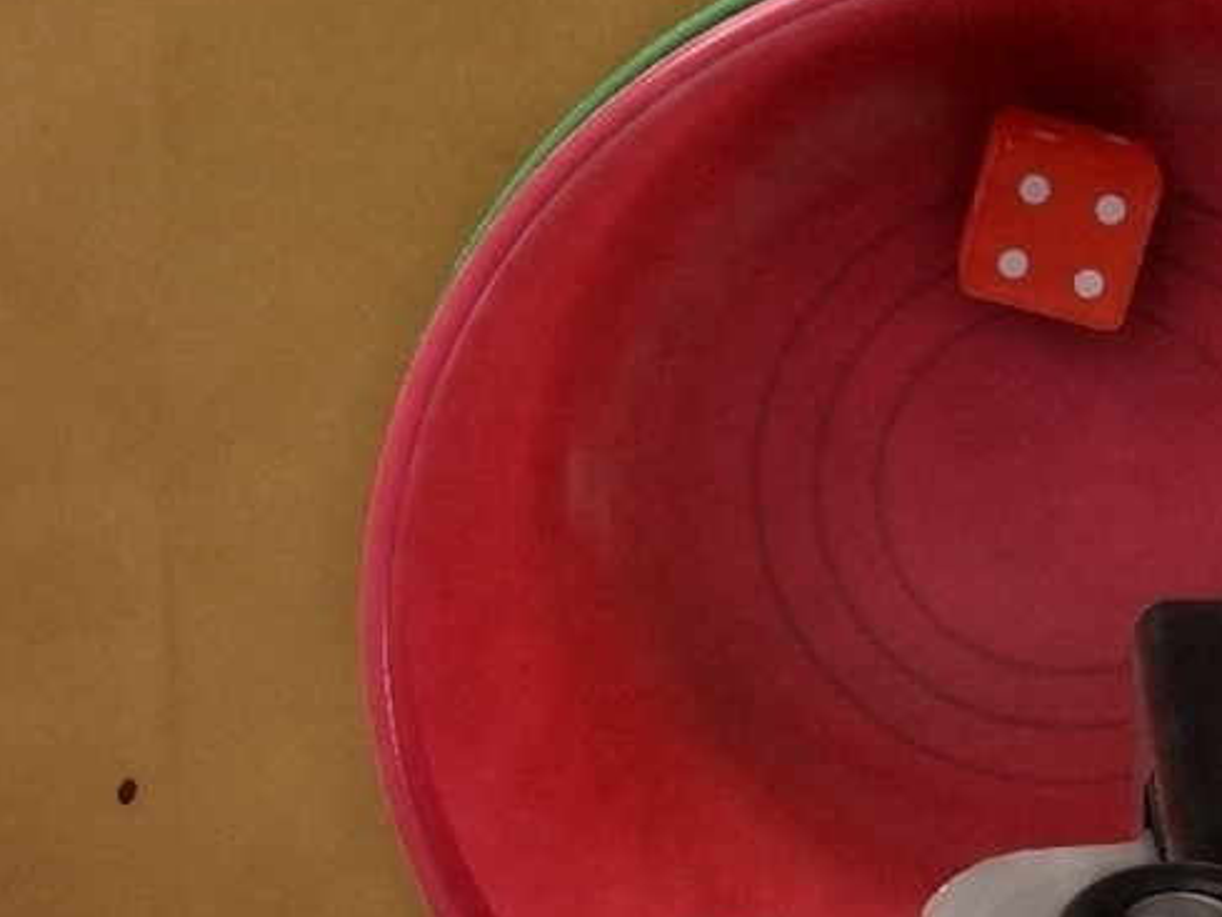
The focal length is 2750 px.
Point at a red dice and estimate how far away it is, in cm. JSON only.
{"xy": [1038, 181], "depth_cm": 24.2}
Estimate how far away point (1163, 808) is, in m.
0.140
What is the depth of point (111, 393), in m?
0.271
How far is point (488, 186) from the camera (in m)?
0.265
